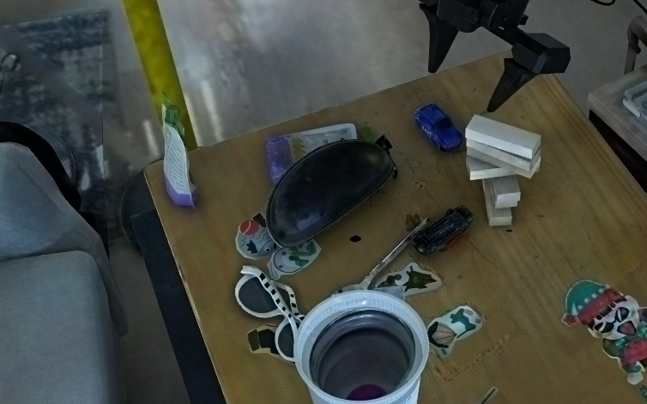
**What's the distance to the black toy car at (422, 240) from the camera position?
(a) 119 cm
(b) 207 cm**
(a)

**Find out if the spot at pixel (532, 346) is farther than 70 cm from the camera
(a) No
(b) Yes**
(b)

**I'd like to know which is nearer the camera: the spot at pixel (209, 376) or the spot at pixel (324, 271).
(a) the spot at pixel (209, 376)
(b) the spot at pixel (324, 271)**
(b)

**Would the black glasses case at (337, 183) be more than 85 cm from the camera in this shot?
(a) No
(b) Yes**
(b)

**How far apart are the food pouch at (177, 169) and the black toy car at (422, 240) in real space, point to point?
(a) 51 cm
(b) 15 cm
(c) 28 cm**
(c)

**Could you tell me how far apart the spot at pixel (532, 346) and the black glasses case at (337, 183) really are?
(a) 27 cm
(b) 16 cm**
(a)

